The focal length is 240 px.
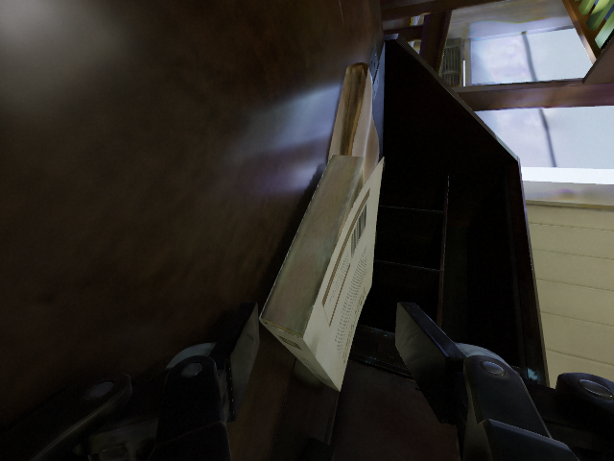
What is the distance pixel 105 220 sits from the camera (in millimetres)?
63

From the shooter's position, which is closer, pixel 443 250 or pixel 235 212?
pixel 235 212

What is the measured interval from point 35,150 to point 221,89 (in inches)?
2.45

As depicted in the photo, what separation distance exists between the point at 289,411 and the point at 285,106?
199 millimetres

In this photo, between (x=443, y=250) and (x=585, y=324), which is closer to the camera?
(x=443, y=250)

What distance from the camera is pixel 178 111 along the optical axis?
79 millimetres

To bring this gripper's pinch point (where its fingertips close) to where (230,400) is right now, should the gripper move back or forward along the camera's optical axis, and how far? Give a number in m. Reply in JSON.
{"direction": "back", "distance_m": 0.042}

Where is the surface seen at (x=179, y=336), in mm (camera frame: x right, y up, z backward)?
(-46, -38, -84)

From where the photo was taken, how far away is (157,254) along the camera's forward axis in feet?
0.249

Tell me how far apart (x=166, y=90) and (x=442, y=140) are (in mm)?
504

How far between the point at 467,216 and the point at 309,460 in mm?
640

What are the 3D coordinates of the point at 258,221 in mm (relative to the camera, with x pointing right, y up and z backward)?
(-24, 5, -119)

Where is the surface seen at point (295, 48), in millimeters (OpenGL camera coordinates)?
(-7, 107, -139)

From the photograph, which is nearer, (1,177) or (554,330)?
(1,177)

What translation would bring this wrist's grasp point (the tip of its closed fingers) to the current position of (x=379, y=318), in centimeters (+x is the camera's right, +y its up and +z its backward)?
(17.8, -18.5, -49.6)

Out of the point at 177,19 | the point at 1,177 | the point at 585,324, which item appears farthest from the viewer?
the point at 585,324

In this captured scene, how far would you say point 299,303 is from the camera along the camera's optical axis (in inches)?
4.17

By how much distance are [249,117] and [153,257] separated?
2.87 inches

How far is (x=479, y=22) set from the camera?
3.907 ft

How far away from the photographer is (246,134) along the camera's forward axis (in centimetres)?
10.7

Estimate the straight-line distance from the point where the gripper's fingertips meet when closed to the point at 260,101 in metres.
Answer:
0.109

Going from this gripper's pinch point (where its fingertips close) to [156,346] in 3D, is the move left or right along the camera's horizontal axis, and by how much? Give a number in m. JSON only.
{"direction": "left", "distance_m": 0.058}

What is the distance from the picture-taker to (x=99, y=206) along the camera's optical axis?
62mm

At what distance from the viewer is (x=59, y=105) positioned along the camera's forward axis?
0.054 meters

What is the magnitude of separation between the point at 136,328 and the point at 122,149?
5.3 cm

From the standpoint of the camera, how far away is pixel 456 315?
567 millimetres

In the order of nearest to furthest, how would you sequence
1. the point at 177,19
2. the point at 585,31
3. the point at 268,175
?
the point at 177,19
the point at 268,175
the point at 585,31
